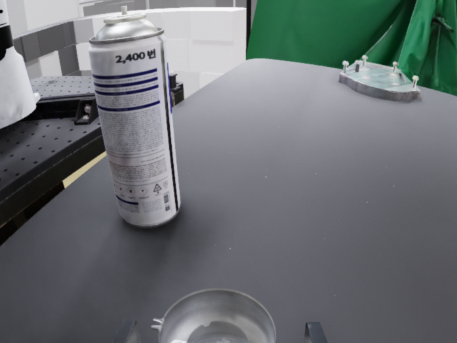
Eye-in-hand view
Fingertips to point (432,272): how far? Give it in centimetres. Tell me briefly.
Point (432,272) lies roughly 19.9 cm from the fingertips.
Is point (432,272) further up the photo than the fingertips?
Yes.
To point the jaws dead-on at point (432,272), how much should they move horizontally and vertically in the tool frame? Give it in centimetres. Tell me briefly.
You'd move 18.2 cm to the right and 1.5 cm down.
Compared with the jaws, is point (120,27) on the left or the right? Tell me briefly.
In this image, point (120,27) sits on the gripper's left.
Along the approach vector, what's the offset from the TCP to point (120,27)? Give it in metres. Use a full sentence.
The approach-axis offset between the TCP and point (120,27) is 0.083 m.
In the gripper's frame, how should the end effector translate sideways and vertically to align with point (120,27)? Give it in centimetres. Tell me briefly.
It's 7.0 cm to the left and 17.2 cm up.
